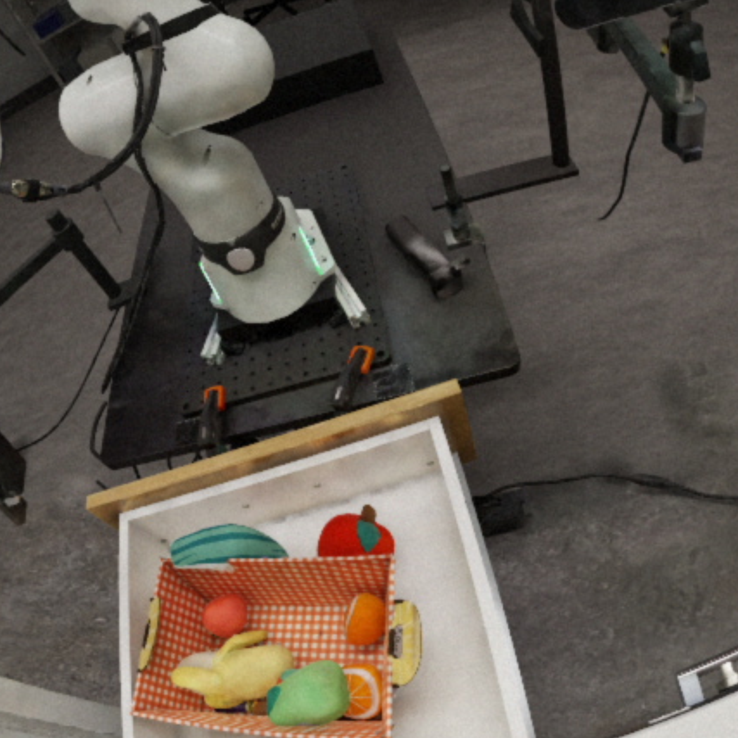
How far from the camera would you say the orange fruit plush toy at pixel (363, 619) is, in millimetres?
582
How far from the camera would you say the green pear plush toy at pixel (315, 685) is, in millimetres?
516
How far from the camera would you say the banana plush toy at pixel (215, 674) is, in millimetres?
573
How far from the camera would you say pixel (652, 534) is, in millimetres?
1290
